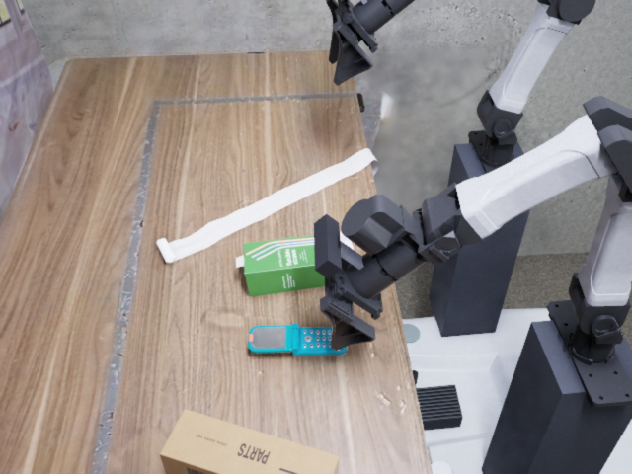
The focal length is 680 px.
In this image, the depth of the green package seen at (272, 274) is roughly 114.0 centimetres.
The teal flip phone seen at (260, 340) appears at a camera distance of 107.1 centimetres.
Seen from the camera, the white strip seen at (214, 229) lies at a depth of 128.7 centimetres.
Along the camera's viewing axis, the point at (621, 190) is 82.6 centimetres out.
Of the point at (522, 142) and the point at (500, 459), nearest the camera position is the point at (500, 459).
